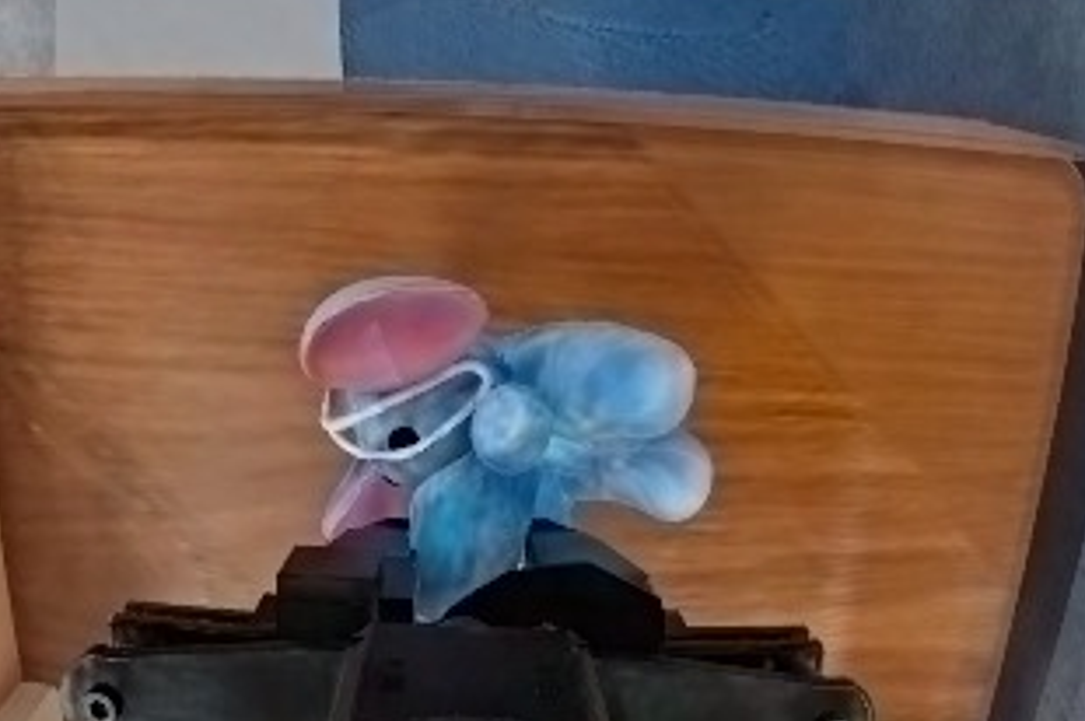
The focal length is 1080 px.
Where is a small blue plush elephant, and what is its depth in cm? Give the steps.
Pixel: (407, 376)
Edges: (357, 455), (685, 414)
Size in pixels = √((685 − 357)² + (455 − 414)²) = 331 px
True size ≈ 5.4 cm
Depth = focal length × true size / size in pixels = 1080 × 5.4 / 331 = 17.6 cm
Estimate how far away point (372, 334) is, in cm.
16.7
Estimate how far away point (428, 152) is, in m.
0.229
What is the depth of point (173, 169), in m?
0.230
